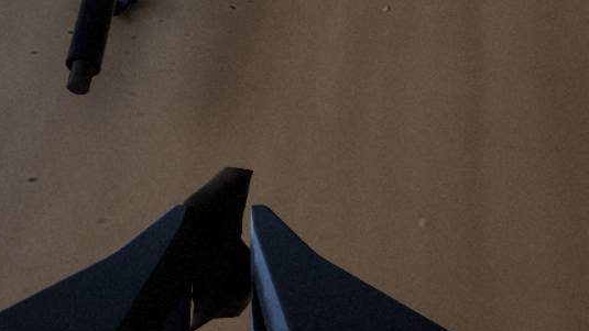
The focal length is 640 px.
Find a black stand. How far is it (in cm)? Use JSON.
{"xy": [91, 41], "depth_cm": 27.0}
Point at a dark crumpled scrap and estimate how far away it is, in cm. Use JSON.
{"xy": [215, 249], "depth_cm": 11.8}
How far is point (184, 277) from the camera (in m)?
0.104
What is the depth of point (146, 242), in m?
0.090
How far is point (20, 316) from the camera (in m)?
0.062
